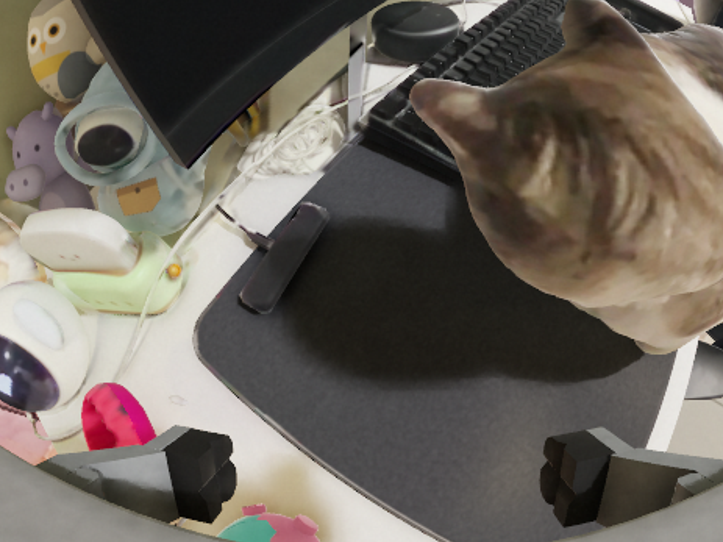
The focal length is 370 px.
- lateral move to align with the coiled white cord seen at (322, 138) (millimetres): 58 to the left
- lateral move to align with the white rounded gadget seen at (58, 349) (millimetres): 218 to the left
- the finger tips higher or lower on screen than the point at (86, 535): higher
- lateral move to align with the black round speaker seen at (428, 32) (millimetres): 39 to the right
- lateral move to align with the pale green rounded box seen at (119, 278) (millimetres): 185 to the left
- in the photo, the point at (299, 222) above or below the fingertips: above
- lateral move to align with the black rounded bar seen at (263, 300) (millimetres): 84 to the left
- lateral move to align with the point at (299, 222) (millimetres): 66 to the left
